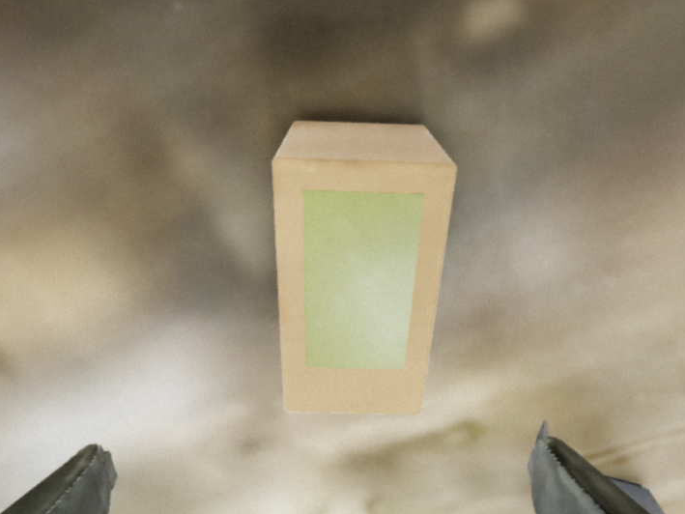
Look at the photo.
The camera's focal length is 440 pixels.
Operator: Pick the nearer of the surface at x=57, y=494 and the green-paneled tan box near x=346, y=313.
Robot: The surface at x=57, y=494
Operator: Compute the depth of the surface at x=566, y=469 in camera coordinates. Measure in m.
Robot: Around 0.08 m
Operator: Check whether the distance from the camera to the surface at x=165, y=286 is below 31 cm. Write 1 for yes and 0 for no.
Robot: 1
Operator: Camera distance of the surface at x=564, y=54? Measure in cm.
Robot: Around 18 cm
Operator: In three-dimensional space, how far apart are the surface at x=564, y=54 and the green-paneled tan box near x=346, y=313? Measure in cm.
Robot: Around 14 cm
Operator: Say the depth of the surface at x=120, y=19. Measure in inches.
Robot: Around 7 in
